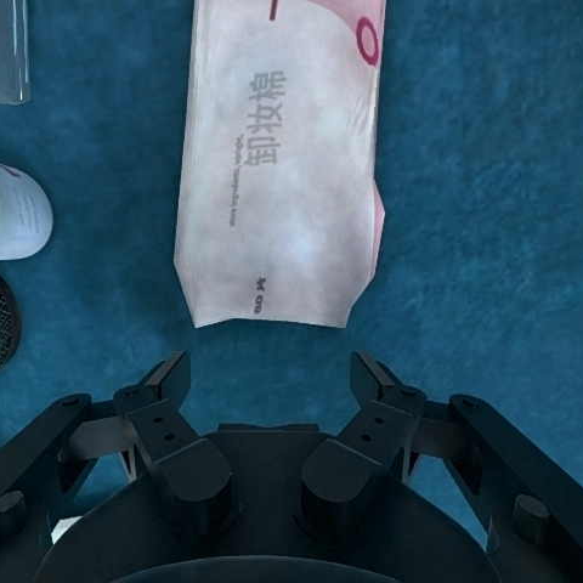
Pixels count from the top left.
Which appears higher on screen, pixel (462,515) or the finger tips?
the finger tips
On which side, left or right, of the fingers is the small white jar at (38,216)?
left
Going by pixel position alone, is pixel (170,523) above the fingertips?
no
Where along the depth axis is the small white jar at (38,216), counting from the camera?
14.5 centimeters
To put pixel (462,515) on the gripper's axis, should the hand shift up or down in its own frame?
down
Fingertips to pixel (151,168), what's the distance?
12.7 centimeters
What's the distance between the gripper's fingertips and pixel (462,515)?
18.1 centimeters
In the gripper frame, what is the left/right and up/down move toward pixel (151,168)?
left: 6.6 centimeters, then up: 10.7 centimeters
